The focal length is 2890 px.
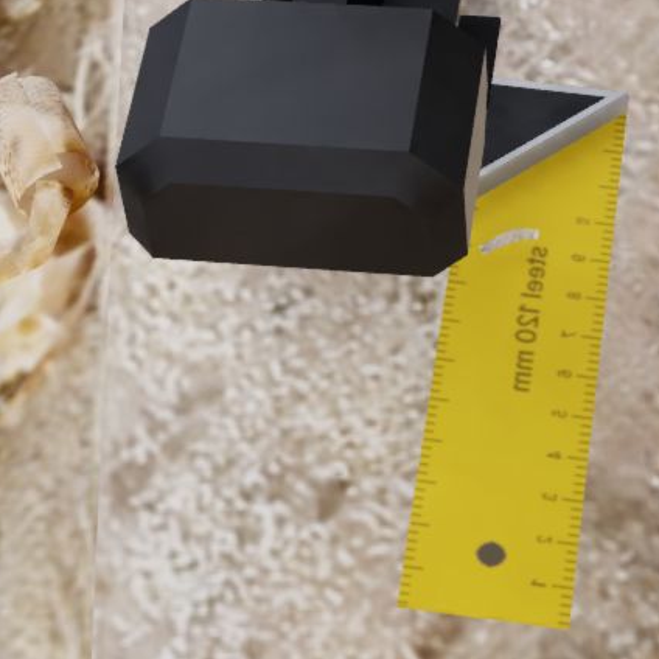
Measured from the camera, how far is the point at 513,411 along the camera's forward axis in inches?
22.93

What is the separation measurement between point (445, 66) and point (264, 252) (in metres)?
0.046

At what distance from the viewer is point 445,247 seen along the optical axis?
1.662 feet

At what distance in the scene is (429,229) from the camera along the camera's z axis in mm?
500

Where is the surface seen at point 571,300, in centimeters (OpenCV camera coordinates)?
(5.0, -0.6, 59.9)

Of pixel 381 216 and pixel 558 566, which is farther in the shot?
pixel 558 566

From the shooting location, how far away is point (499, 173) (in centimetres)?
61.4

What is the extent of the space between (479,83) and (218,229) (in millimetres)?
53

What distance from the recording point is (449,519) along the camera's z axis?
0.567 meters

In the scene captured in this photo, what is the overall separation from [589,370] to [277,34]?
11.6cm

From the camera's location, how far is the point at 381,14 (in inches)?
20.16

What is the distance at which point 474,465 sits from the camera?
57.5 cm

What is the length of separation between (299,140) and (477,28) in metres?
0.069

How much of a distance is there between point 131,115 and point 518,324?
0.383ft

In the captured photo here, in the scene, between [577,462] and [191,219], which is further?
[577,462]

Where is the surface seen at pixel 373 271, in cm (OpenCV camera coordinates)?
(0.8, -1.0, 51.1)

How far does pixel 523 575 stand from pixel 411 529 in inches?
0.94

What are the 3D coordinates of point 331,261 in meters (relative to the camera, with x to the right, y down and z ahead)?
(0.000, -0.012, 0.511)

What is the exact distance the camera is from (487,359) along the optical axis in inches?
23.23

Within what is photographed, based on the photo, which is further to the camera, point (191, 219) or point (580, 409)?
point (580, 409)

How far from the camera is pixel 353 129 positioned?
49.6 cm
